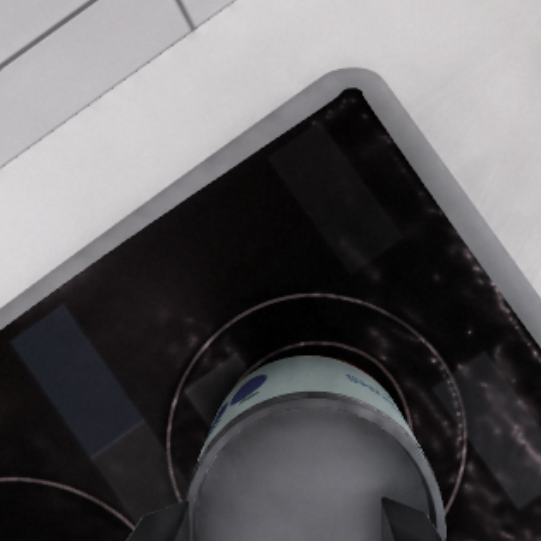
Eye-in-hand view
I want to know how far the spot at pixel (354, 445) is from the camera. 10.5 cm
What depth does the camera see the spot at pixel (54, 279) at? 13.2 cm
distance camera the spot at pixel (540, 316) 12.4 cm
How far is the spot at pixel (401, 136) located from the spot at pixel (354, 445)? 8.8 cm
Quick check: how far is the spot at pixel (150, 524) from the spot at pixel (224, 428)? 2.4 cm
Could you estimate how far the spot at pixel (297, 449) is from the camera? 10.6 cm
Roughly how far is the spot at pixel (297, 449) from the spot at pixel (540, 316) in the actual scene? 8.4 cm
